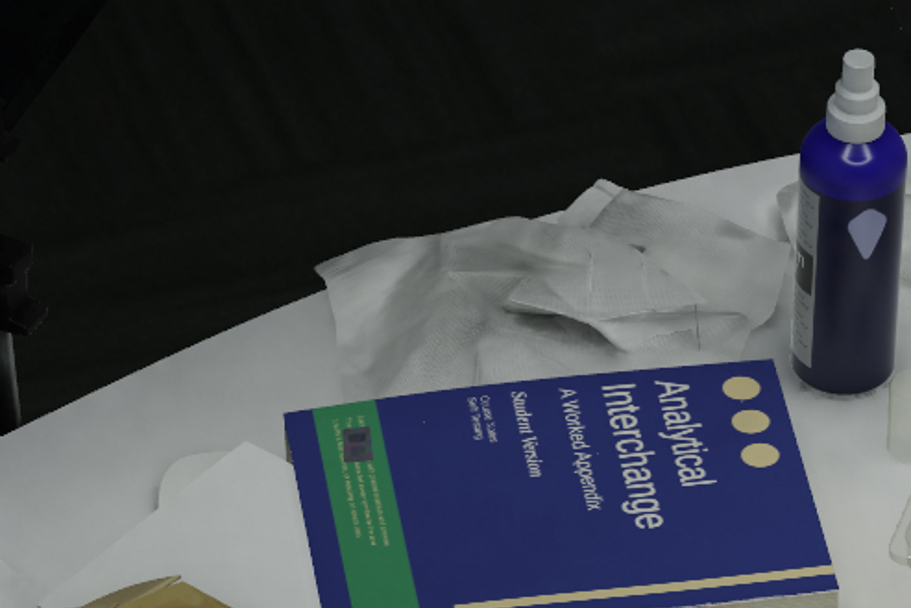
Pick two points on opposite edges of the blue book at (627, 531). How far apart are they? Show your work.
Actual size ≈ 23.6 cm
Opposite edges: (314, 569), (816, 509)
Apparent size = √((816 − 314)² + (569 − 509)²) = 506 px
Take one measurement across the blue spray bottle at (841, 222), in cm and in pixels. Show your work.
Actual size ≈ 5.1 cm
Opposite edges: (796, 220), (903, 225)
Apparent size = √((903 − 796)² + (225 − 220)²) = 107 px
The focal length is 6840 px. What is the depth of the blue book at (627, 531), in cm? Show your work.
Depth = focal length × actual size / apparent size = 6840 × 23.6 / 506 = 319.0 cm
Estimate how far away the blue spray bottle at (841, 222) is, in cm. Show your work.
Depth = focal length × actual size / apparent size = 6840 × 5.1 / 107 = 326.0 cm
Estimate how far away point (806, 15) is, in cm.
491.8
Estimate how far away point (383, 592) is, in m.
3.15
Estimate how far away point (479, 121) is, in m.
4.81
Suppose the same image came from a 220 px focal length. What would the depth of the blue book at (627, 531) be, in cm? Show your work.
Depth = focal length × actual size / apparent size = 220 × 23.6 / 506 = 10.3 cm
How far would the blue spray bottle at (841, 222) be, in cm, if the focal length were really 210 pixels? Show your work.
Depth = focal length × actual size / apparent size = 210 × 5.1 / 107 = 10.0 cm
